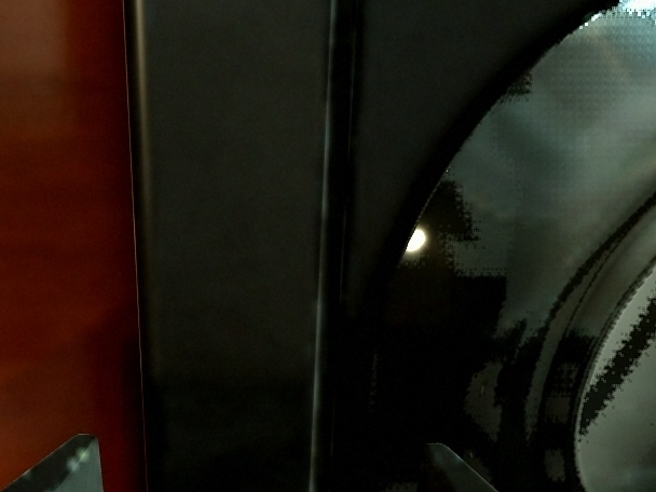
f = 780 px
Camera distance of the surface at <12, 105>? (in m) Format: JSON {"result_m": 0.110}
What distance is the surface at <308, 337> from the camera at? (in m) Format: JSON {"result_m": 0.115}
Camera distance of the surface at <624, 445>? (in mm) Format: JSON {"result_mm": 165}
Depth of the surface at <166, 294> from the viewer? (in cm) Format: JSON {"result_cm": 10.4}
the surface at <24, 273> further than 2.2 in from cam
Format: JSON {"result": true}
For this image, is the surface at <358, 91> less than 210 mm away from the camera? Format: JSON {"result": true}
